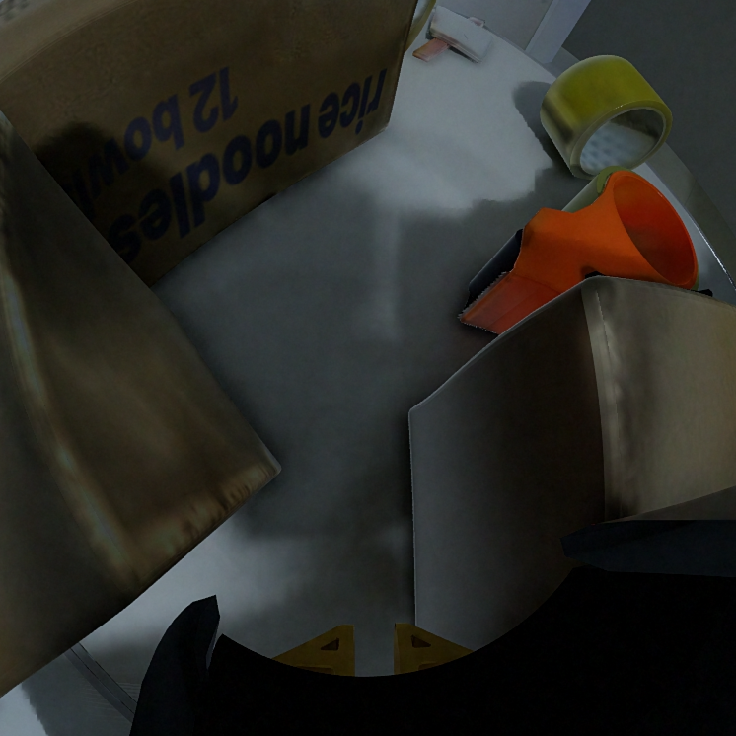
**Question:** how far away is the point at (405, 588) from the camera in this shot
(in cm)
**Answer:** approx. 15.4 cm

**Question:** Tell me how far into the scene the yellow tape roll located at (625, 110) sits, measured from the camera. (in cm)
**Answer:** approx. 15.8 cm

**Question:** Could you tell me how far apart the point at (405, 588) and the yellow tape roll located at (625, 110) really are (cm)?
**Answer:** approx. 30.5 cm

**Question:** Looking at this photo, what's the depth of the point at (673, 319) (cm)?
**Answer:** approx. 4.8 cm

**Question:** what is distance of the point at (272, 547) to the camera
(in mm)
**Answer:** approx. 150 mm

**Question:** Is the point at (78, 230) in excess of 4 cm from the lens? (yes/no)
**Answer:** yes

